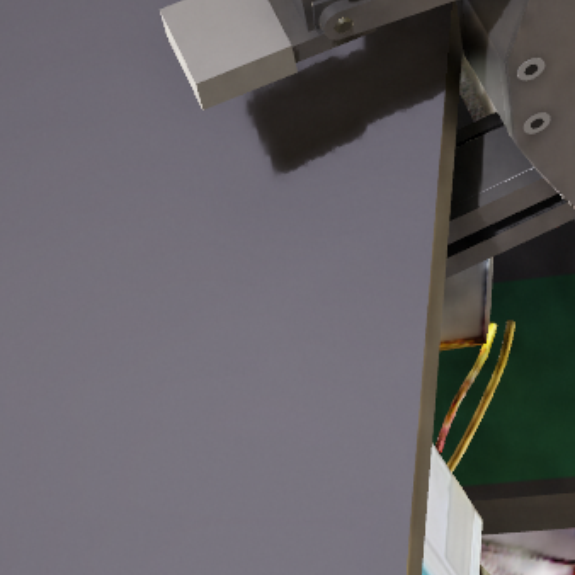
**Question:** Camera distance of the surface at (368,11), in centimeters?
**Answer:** Depth: 42.7 cm.

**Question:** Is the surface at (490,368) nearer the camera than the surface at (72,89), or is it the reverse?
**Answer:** Pretty sure it's the surface at (72,89).

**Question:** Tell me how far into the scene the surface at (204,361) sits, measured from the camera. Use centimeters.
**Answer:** I'd say 45.2 cm.

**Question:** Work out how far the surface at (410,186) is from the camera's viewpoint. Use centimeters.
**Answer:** That's 45.7 cm.

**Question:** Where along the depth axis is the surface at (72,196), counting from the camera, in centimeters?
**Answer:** Maybe 48.4 cm.

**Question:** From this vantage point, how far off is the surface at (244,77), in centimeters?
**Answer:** Approximately 42.9 cm.

